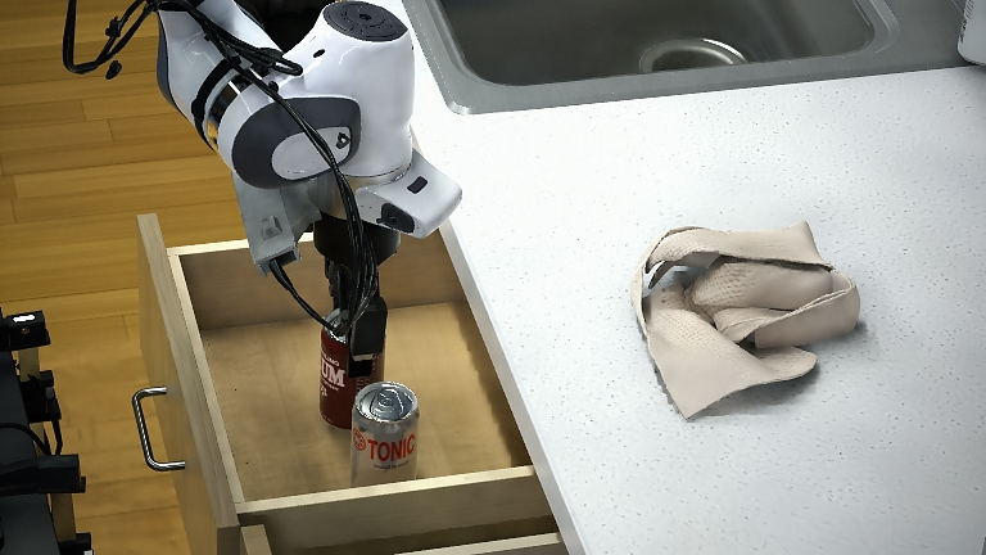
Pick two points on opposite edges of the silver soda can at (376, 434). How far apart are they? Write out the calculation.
True span ~ 5.7 cm
Edge pixels: (351, 434), (418, 436)
Span in pixels = sqrt((418 - 351)**2 + (436 - 434)**2) = 67 px
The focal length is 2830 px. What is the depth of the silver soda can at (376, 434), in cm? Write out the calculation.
Distance = focal length * true span / span in pixels = 2830 * 5.7 / 67 = 240.8 cm
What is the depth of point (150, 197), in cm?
397.6
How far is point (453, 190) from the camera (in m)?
2.376
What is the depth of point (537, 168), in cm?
261.2
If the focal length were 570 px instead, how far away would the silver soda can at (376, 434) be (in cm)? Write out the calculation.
Distance = focal length * true span / span in pixels = 570 * 5.7 / 67 = 48.5 cm
